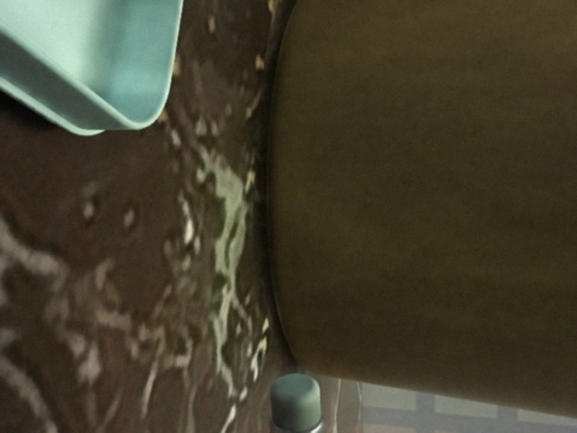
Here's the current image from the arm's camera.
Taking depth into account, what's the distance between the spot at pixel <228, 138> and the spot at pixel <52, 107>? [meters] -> About 0.115 m
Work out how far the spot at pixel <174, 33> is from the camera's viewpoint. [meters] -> About 0.140 m
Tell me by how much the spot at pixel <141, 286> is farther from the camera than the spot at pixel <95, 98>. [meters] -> About 0.061 m
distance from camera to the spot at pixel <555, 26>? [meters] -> About 0.235 m
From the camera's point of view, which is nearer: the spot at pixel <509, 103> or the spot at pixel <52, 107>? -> The spot at pixel <52, 107>
